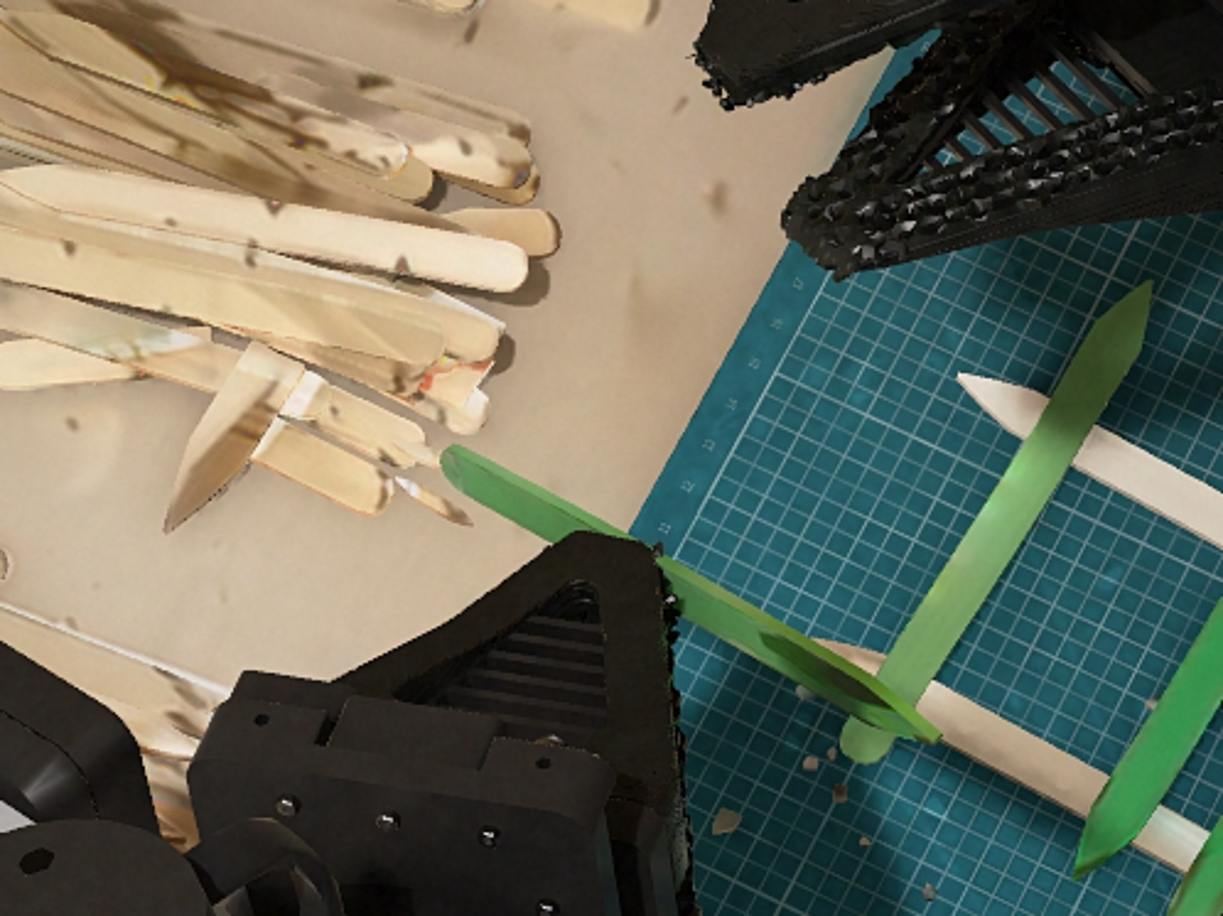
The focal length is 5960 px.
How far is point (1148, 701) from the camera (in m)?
1.146
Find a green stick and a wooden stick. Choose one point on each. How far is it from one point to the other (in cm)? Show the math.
Green stick: at (792, 647), depth ≈ 96.2 cm
Wooden stick: at (239, 426), depth ≈ 116.3 cm
Difference across the image ≈ 10.3 cm
Depth difference = 116.3 − 96.2 = 20.1 cm
Straight-line distance = √(difference across the image² + depth difference²) = √(10.3² + 20.1²) = 22.6 cm
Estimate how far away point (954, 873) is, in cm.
113.2
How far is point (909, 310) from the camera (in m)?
1.180
